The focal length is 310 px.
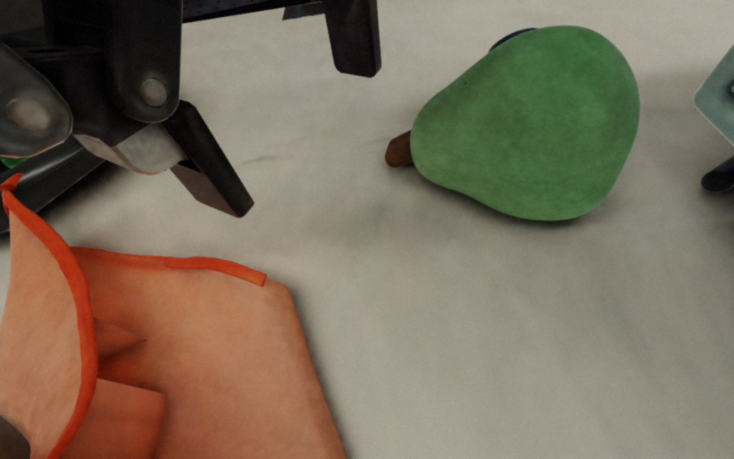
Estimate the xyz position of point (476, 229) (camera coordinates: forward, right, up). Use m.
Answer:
(0.134, 0.047, 0.000)

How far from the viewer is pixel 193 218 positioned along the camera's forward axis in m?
0.159

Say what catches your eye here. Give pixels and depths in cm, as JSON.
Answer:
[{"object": "green plush toy", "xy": [524, 111], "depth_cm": 9.9}]

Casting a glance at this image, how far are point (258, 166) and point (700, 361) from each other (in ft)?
0.651

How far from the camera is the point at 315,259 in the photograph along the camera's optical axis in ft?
0.443

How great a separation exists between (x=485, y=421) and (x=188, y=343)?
0.106 m

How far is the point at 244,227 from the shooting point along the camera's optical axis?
151 mm

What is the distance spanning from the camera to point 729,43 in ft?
0.617

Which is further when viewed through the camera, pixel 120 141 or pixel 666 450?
pixel 666 450

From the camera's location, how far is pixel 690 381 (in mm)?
93

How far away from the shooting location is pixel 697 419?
88mm

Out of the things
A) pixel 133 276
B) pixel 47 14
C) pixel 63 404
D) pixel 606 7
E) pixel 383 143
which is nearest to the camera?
pixel 47 14

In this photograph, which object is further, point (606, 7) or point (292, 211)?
point (606, 7)

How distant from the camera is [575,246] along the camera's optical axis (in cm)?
12.4

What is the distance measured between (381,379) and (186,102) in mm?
98

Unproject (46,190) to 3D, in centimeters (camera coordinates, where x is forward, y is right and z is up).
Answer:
(17.2, -17.7, 2.2)

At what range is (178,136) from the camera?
0.071 meters
